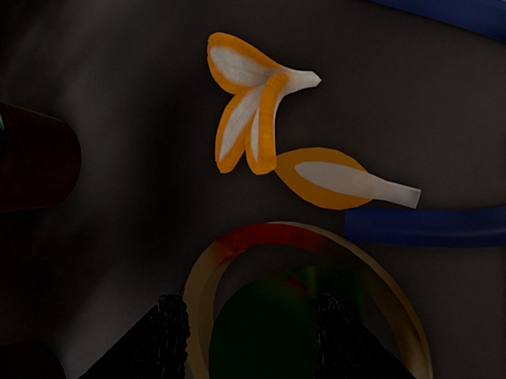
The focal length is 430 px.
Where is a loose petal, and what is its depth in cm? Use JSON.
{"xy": [339, 185], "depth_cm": 14.9}
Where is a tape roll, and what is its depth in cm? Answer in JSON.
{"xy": [294, 232], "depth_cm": 14.9}
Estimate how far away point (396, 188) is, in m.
0.14
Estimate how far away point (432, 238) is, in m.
0.14
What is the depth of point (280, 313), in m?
0.15
